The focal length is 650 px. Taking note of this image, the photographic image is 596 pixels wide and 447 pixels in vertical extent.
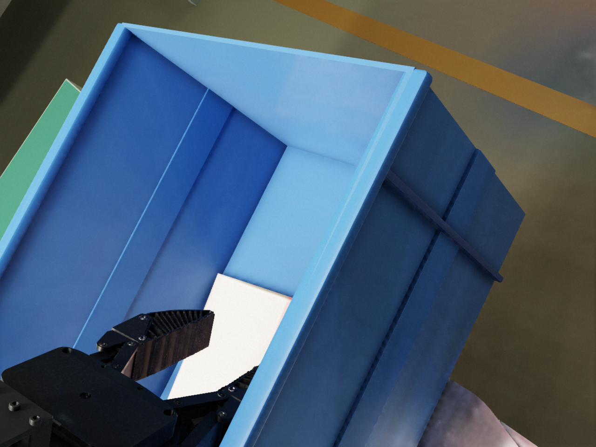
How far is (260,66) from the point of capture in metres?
0.394

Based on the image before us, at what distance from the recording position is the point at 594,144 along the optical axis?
120.4 cm

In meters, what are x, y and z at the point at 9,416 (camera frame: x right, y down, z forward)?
(-0.111, 0.074, 0.252)

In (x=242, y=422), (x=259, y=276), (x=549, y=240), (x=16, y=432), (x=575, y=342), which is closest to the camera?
(x=16, y=432)

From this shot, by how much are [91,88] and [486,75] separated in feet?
3.633

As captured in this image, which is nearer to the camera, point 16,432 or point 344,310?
point 16,432

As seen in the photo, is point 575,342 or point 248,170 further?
point 575,342

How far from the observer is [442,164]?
0.337m

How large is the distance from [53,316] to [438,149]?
31.4 cm

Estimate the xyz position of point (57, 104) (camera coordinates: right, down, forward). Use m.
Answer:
(-0.326, -0.161, 0.886)

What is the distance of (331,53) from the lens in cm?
169.8

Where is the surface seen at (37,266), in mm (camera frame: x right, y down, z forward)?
(-186, 31, 466)

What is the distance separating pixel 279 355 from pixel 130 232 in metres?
0.265

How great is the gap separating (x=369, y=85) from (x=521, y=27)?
3.907 feet

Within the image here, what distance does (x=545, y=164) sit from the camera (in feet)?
4.090

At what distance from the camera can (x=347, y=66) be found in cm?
32.3

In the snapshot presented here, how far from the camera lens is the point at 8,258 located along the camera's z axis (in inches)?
17.64

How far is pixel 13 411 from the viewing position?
10.04 inches

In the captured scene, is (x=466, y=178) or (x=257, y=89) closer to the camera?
(x=466, y=178)

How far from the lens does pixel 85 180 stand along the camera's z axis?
473 mm

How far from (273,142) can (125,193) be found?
14.6cm

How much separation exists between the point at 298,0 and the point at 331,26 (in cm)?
18.2

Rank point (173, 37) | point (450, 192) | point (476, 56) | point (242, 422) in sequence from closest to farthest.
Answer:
point (242, 422) < point (450, 192) < point (173, 37) < point (476, 56)
